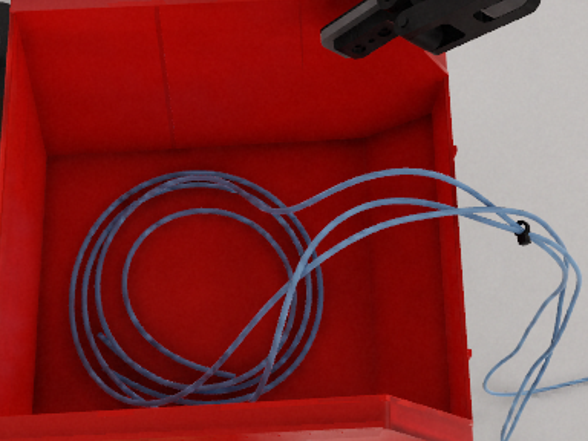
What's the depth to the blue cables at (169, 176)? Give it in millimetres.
Approximately 740 mm.
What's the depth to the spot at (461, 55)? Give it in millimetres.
Approximately 1155 mm.
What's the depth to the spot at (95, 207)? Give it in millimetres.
Approximately 732 mm.
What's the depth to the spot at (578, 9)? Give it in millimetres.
Approximately 1181 mm.
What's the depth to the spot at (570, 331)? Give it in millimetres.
Approximately 1049 mm.
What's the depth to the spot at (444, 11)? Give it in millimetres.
Approximately 575 mm.
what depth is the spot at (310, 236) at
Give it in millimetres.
Maybe 734 mm.
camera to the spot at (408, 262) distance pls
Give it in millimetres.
Looks like 714 mm.
